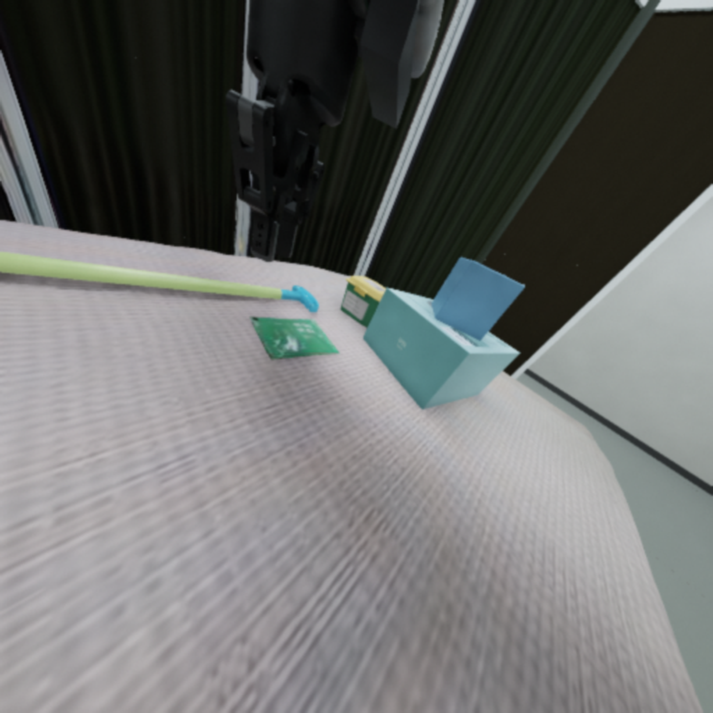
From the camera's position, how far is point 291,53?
0.444 feet

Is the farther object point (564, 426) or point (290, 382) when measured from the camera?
point (564, 426)

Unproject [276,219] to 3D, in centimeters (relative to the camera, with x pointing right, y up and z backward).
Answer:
(-7.2, 12.4, -19.0)

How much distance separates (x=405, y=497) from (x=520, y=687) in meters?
0.099

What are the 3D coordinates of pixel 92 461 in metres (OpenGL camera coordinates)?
(-0.150, -0.060, -0.120)

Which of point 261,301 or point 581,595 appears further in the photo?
point 261,301

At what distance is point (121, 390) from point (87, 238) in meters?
0.304

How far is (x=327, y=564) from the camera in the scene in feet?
0.406

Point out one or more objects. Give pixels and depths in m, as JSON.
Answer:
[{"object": "large teal box", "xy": [437, 355], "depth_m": 0.256}, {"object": "green toy tube", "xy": [103, 275], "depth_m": 0.221}, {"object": "green flat packet", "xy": [288, 343], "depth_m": 0.269}, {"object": "small blue box", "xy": [475, 291], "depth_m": 0.259}]

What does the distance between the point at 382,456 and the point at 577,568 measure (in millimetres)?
192

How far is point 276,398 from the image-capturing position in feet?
0.662

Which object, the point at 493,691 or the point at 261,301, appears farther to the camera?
the point at 261,301

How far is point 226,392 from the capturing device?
18.7cm

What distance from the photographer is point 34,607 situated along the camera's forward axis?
3.22 inches

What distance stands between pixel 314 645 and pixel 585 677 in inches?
6.80

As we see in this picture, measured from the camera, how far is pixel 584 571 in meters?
0.184

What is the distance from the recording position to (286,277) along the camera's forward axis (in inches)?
18.25

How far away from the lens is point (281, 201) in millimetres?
187
